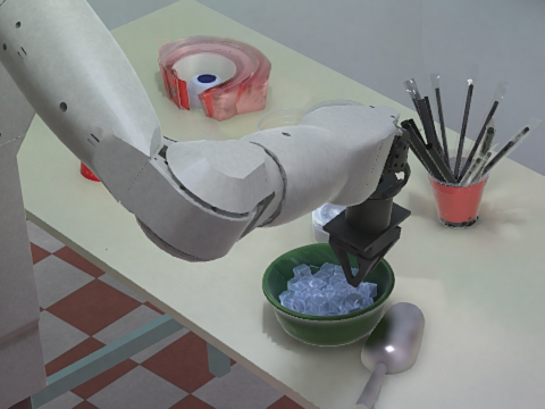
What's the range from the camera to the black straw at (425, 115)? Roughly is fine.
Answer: About 2.6 m.
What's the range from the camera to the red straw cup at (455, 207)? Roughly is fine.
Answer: About 2.6 m.
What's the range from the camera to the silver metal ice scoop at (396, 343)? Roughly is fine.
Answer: About 2.4 m.
